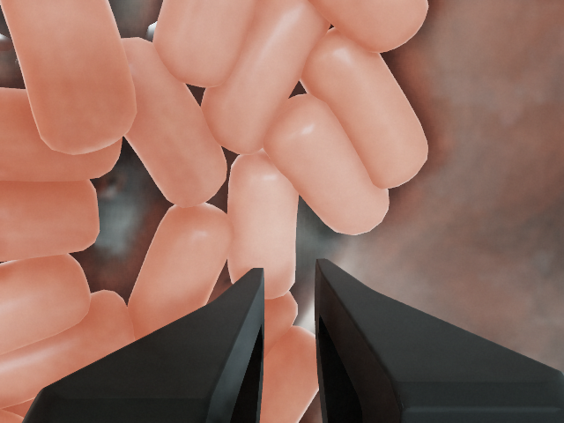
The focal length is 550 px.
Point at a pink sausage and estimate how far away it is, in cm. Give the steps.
Position in the image: (391, 124)
Edge pixels: (319, 40), (416, 174)
Span in pixels = √((416 - 319)² + (174 - 40)²) = 165 px
Real span ≈ 3.9 cm
Distance = focal length · real span / span in pixels = 550 · 3.9 / 165 = 13.0 cm
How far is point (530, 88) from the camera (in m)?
0.117
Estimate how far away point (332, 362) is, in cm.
11.4
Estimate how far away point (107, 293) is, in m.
0.136
